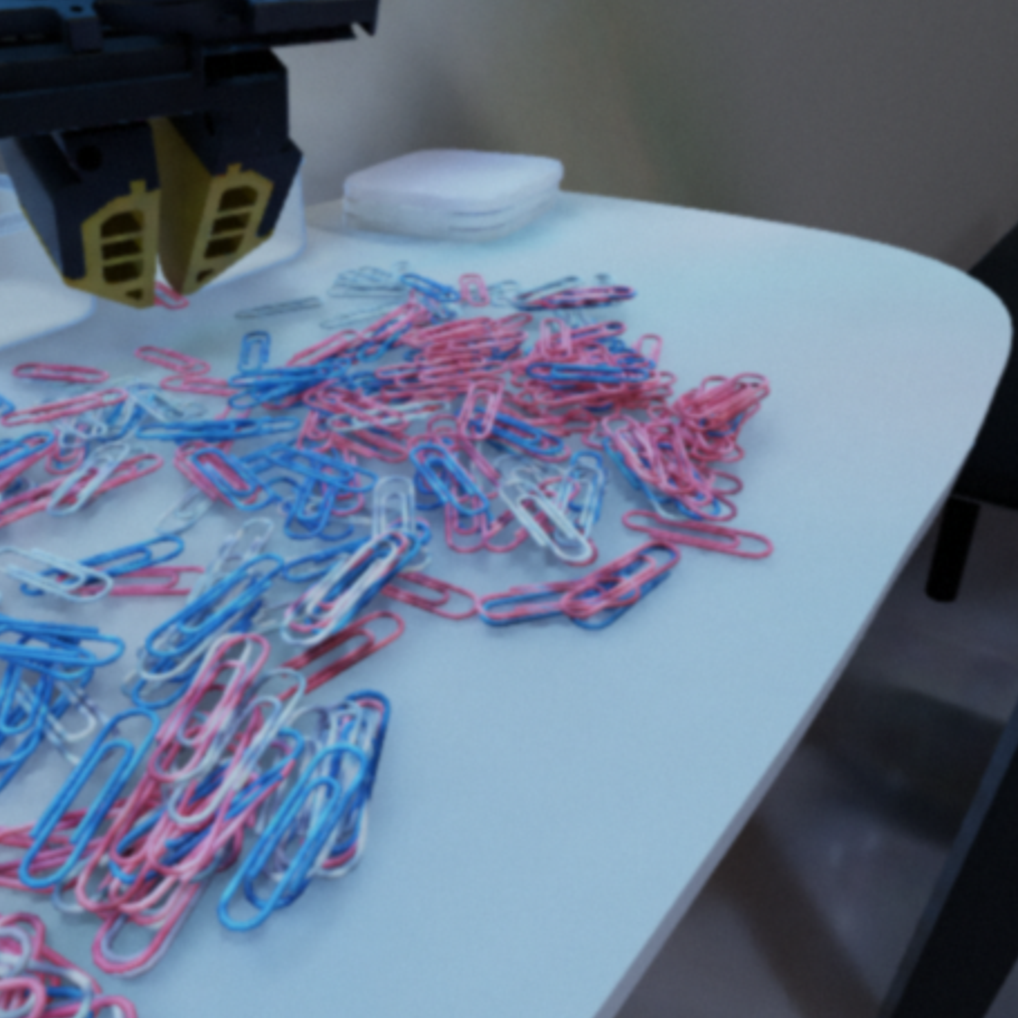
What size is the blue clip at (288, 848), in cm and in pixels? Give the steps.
Physical size: about 3.1 cm
Endpoints: (235, 930), (355, 745)
Apparent size = sqrt((355 - 235)^2 + (930 - 745)^2) = 221 px
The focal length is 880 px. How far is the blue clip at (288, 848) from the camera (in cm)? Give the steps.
Distance from the camera = focal length * physical size / apparent size = 880 * 3.1 / 221 = 12.3 cm
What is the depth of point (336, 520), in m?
0.188
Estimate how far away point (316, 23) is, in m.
0.204
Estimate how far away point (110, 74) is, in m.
0.186
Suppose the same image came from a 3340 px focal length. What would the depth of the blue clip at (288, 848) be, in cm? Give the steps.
Distance from the camera = focal length * physical size / apparent size = 3340 * 3.1 / 221 = 46.9 cm
